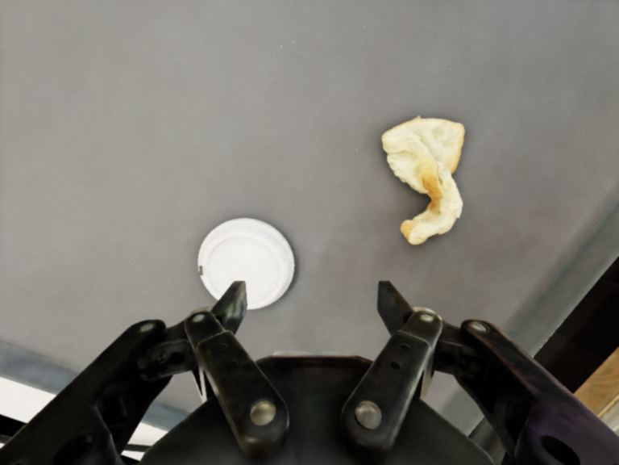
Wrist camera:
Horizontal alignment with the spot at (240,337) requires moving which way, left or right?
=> Left.
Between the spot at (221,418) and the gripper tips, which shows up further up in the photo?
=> The gripper tips.
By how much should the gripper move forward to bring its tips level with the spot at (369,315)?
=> Roughly 65 millimeters.
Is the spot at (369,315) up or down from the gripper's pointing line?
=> Down.
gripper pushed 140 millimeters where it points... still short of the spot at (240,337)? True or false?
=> False.
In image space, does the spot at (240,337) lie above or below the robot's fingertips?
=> Below.
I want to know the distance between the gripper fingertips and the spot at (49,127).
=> Roughly 264 millimeters.
